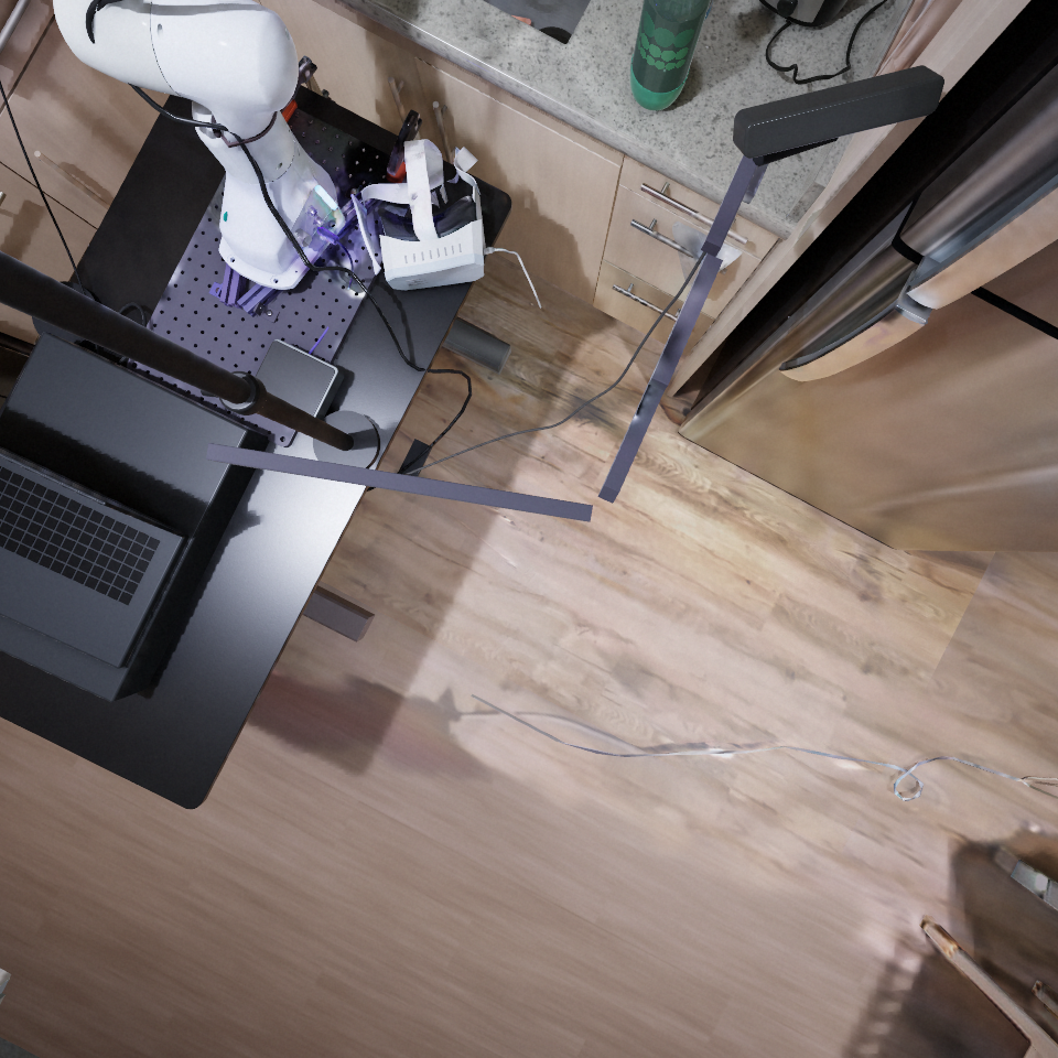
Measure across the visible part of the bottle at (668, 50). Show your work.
Physical span ≈ 8.2 cm
Edge pixels: (636, 41), (692, 58)
Span in the image = √((692 − 636)² + (58 − 41)²) = 59 px
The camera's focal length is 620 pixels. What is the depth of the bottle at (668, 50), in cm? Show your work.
Distance = focal length × physical span ÷ span in the image = 620 × 8.2 ÷ 59 = 86.2 cm
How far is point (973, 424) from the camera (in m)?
0.94
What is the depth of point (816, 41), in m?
0.99
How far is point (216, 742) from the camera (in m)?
1.07
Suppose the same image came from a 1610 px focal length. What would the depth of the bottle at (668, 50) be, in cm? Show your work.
Distance = focal length × physical span ÷ span in the image = 1610 × 8.2 ÷ 59 = 223.8 cm
